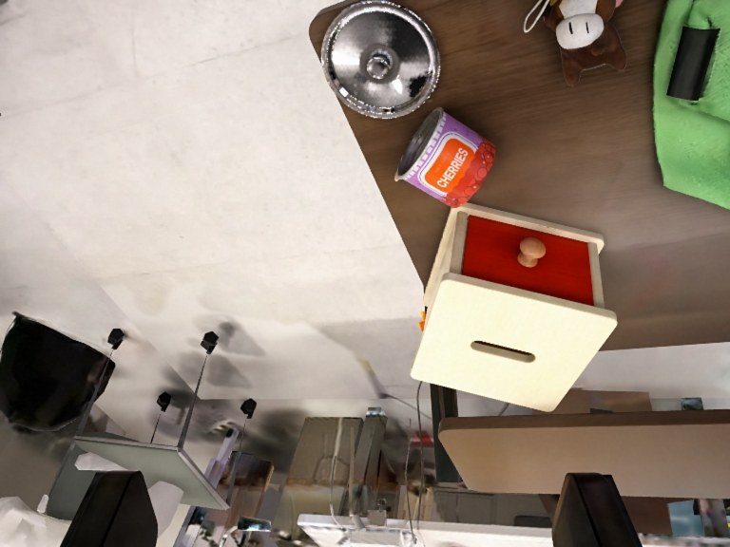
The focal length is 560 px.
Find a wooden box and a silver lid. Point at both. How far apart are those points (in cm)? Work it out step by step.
Wooden box: at (542, 278), depth: about 48.8 cm
Silver lid: at (393, 47), depth: about 44.3 cm
Difference across the image: about 22.5 cm
Depth difference = 48.8 - 44.3 = 4.5 cm
Straight-line distance = sqrt(difference across the image^2 + depth difference^2) = sqrt(22.5^2 + 4.5^2) = 22.9 cm
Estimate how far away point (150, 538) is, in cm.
11.0
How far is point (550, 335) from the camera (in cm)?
48.3
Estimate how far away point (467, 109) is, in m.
0.471
